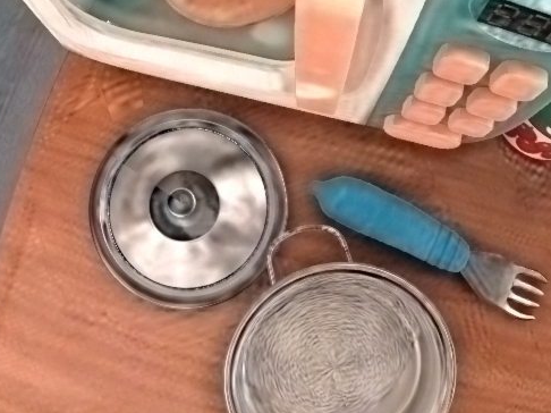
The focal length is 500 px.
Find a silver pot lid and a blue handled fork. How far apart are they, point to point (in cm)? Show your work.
Silver pot lid: at (191, 177), depth ≈ 23.9 cm
Blue handled fork: at (354, 195), depth ≈ 22.6 cm
Offset in the image plane ≈ 7.7 cm
Depth offset = 23.9 - 22.6 = 1.3 cm
Straight-line distance = √(offset in the image plane² + depth offset²) = √(7.7² + 1.3²) = 7.8 cm
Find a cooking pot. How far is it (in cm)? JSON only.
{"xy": [355, 365], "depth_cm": 22.2}
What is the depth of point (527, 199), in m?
0.242
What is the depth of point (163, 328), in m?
0.227
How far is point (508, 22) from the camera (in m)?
0.122
